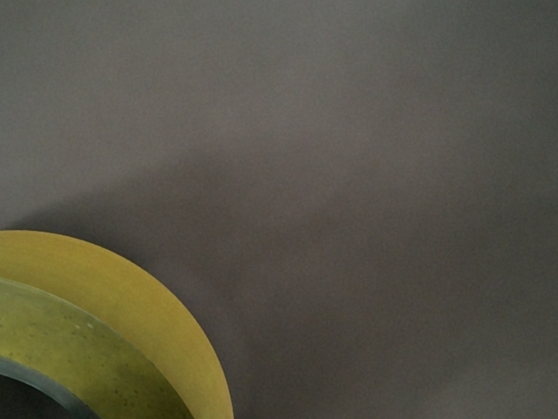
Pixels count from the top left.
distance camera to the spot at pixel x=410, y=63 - 19 cm.
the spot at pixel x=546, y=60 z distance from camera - 19 cm.
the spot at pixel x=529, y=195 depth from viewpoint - 19 cm.
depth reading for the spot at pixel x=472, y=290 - 20 cm.
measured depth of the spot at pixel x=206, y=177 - 19 cm.
